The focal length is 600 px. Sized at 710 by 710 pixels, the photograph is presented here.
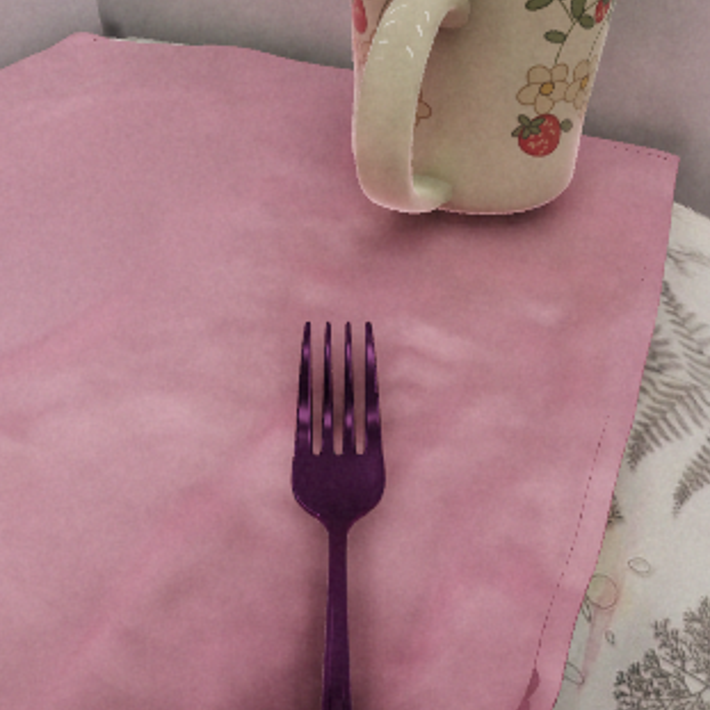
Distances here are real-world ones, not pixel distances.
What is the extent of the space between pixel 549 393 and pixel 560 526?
0.142 ft

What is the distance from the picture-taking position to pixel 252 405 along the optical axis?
0.169 metres

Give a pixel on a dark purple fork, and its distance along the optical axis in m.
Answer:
(316, 485), 0.148 m

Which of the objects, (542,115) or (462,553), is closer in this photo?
(462,553)

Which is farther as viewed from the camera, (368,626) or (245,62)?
(245,62)

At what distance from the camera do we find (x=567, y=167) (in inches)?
8.70

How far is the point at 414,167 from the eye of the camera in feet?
0.703

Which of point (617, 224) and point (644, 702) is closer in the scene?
point (644, 702)

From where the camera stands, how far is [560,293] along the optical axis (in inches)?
7.81

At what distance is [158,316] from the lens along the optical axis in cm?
18.7

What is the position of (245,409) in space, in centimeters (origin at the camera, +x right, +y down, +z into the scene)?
(-3.1, 1.5, 16.7)

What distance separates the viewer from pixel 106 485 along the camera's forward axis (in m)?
0.148

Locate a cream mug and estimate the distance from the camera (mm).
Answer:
(482, 81), 180 mm

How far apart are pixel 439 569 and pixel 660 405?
0.092 metres

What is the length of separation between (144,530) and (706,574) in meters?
0.150

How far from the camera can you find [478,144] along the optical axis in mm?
199

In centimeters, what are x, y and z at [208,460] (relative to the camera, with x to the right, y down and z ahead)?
(-4.0, 2.8, 15.6)

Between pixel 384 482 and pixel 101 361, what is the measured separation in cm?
9.4

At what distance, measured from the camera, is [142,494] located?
0.148 metres
